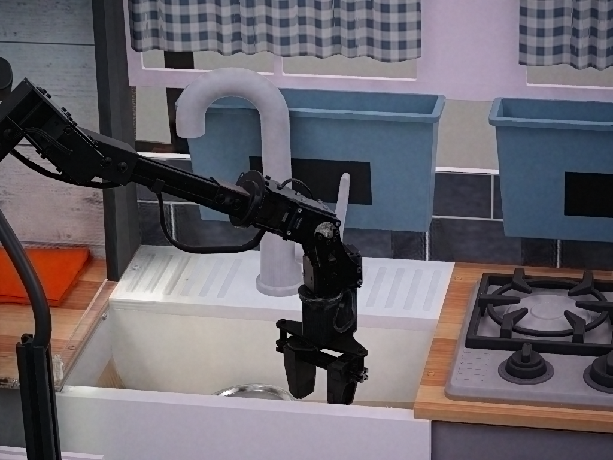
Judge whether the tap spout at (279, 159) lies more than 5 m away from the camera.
No
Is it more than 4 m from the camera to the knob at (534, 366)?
No
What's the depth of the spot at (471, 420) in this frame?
~1.80 m
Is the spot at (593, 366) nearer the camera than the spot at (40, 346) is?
No
